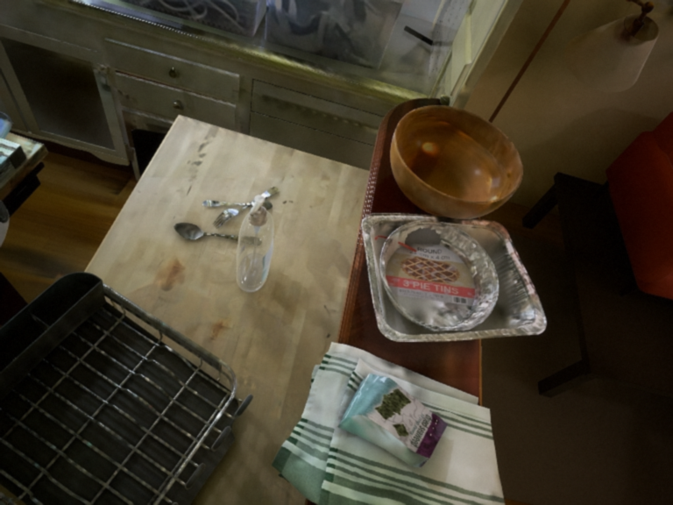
Would you say the kitchen drawer at x=158, y=66 lies more than 61 centimetres from where the camera is? yes
In terms of distance to the camera, which is greater: the wooden bowl at x=479, y=164 or the dark grey utensil holder at x=87, y=295? the wooden bowl
Is the spot at pixel x=478, y=343 further back in the scene than the spot at pixel x=442, y=440? yes
